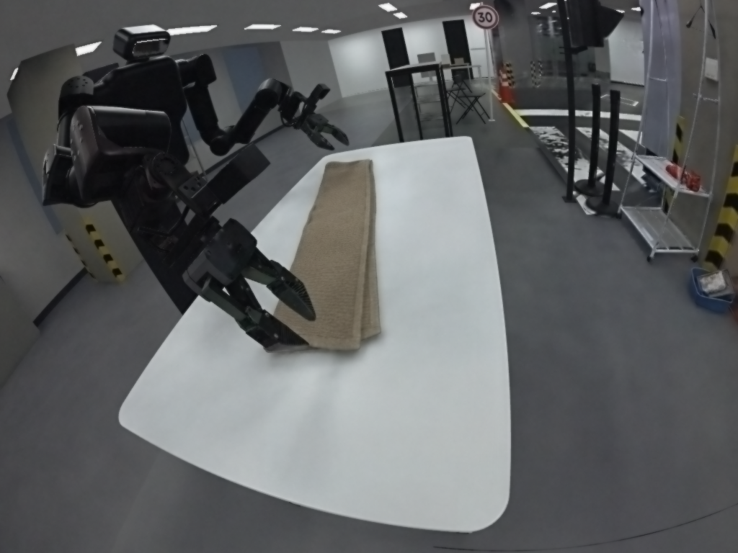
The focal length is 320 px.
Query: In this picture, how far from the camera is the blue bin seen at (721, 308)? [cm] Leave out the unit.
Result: 92.9
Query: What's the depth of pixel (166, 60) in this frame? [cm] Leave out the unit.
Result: 64.2
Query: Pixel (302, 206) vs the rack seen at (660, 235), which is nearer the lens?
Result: pixel (302, 206)
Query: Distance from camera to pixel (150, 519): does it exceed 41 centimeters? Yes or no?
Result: yes
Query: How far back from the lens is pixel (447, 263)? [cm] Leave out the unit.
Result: 52.4
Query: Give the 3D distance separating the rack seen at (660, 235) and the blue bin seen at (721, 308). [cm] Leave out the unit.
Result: 55.6
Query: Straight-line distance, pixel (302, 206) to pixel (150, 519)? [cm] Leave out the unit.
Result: 143.4
